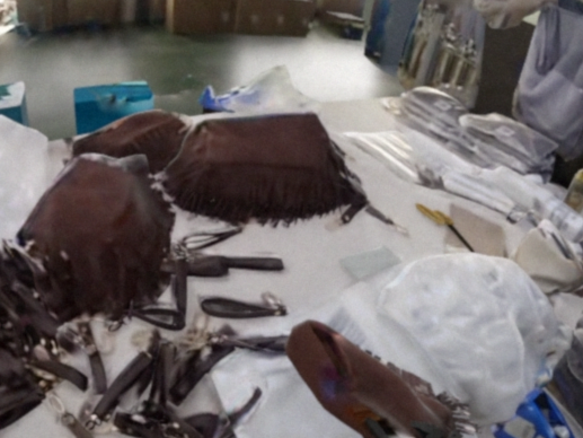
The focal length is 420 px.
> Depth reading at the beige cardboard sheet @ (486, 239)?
The depth is 41.5 in.
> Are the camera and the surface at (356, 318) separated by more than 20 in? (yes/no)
yes
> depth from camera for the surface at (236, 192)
Around 36.9 in.
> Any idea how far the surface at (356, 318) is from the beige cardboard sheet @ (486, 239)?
Roughly 20.9 in in a straight line.
